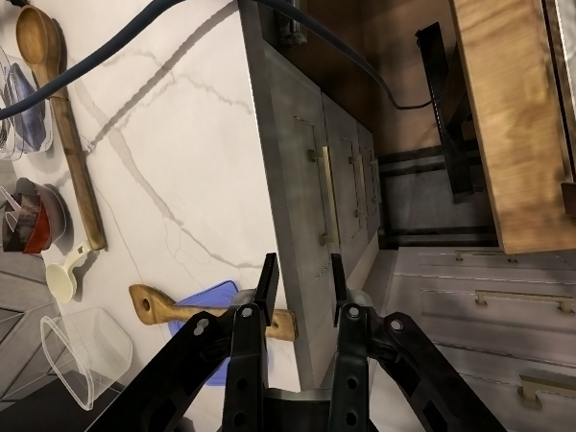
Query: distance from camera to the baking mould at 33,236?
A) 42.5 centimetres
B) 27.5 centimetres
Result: A) 42.5 centimetres
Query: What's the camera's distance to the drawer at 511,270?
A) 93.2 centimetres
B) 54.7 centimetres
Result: B) 54.7 centimetres
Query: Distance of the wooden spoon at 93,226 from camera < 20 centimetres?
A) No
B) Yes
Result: A) No
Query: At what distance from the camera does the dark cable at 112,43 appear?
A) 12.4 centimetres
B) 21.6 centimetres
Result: B) 21.6 centimetres
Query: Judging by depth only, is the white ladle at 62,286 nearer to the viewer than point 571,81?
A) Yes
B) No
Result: B) No
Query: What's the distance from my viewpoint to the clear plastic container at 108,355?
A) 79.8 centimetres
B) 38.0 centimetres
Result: B) 38.0 centimetres
